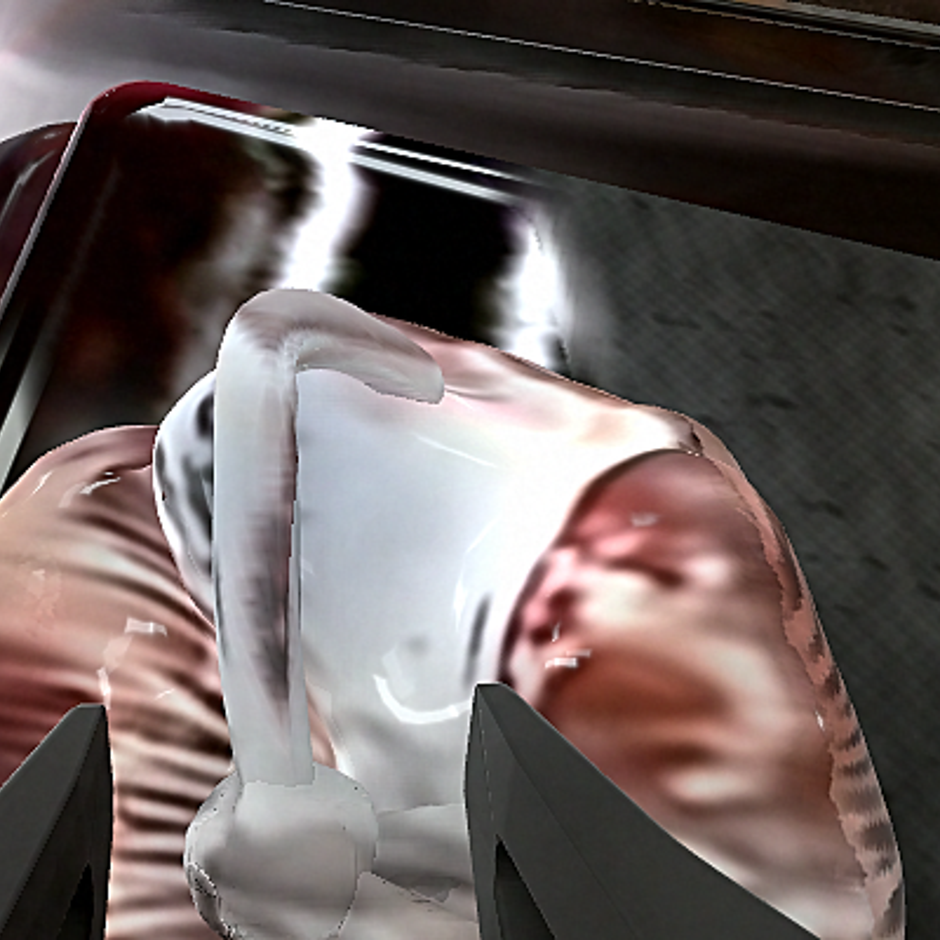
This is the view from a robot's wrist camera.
offset fingertips→the spot at (121, 27), gripper frame, all three axes
left: 5.4 centimetres, up: 0.5 centimetres, forward: 36.6 centimetres
Which is nearer to the fingertips of the gripper, the spot at (15, 85) or the spot at (400, 609)?
the spot at (400, 609)
